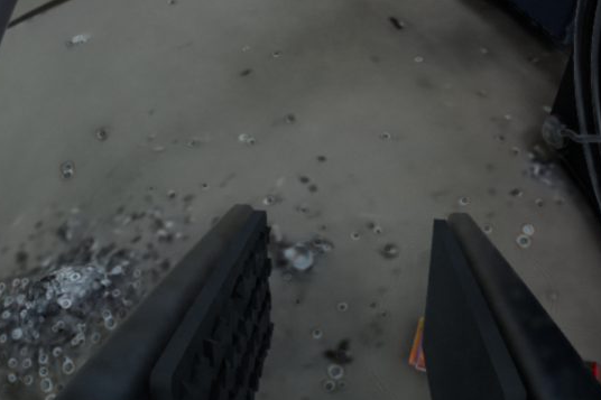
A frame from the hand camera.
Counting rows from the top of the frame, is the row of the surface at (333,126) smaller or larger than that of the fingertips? smaller
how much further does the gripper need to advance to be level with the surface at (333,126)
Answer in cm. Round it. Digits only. 7
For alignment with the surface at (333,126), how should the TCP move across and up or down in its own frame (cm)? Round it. 1 to the left / 2 up
